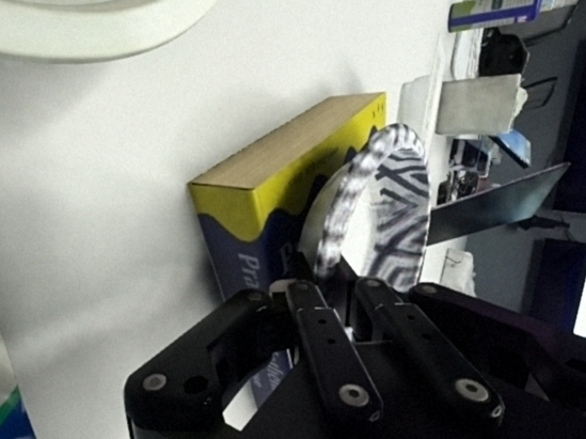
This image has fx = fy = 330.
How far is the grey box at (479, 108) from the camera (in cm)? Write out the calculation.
Physical span ≈ 11.2 cm
Endpoints: (478, 78), (481, 134)
Span in pixels = √((481 − 478)² + (134 − 78)²) = 56 px
Depth = focal length × physical span ÷ span in pixels = 330 × 11.2 ÷ 56 = 66.0 cm
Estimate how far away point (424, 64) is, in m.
0.556
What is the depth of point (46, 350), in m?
0.127
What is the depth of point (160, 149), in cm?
15.5
